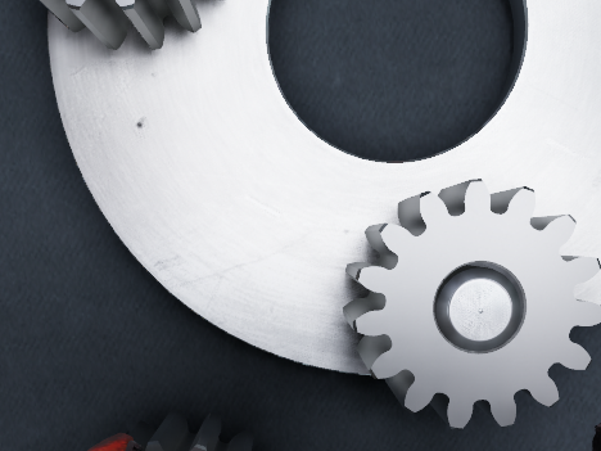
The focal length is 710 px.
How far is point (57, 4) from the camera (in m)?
0.12
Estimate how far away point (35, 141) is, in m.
0.15
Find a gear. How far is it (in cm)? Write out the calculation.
Position in the image: (392, 318)
Edge pixels: (362, 359), (575, 255)
Size in the image = √((575 − 362)² + (359 − 255)²) = 237 px
True size ≈ 4.0 cm
Distance = focal length × true size ÷ size in the image = 710 × 4.0 ÷ 237 = 12.0 cm
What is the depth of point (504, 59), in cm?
14.7
